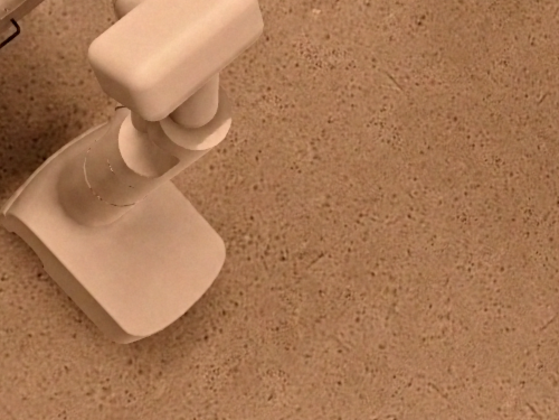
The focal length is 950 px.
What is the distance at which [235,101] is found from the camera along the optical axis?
279.2cm

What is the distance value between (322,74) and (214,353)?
2.938ft

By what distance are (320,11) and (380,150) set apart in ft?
1.497

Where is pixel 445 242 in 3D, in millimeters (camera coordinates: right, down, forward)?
(510, 101, 2998)

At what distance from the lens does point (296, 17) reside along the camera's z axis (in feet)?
9.476

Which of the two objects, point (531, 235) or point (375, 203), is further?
point (531, 235)

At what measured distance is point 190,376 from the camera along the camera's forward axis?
2665mm

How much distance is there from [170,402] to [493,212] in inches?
46.90

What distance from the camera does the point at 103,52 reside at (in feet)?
4.177

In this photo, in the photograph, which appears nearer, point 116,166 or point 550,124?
point 116,166

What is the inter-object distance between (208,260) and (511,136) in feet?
3.987

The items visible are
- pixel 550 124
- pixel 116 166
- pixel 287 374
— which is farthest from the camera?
pixel 550 124

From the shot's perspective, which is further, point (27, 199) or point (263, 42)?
point (263, 42)

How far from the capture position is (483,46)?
3.112 metres

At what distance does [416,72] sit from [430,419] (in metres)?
1.066

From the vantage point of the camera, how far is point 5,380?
2.479 metres

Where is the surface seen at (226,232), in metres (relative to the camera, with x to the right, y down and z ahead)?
(-0.153, 0.064, 2.744)

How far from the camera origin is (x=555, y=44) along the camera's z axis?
3.210 metres

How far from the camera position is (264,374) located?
274.5 centimetres

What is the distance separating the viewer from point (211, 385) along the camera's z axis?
2.685 meters

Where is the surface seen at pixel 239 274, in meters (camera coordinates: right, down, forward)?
(-0.115, 0.187, 2.747)

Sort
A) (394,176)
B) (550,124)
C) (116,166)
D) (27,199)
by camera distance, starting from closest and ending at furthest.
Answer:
(116,166) < (27,199) < (394,176) < (550,124)

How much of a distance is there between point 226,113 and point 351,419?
63.53 inches
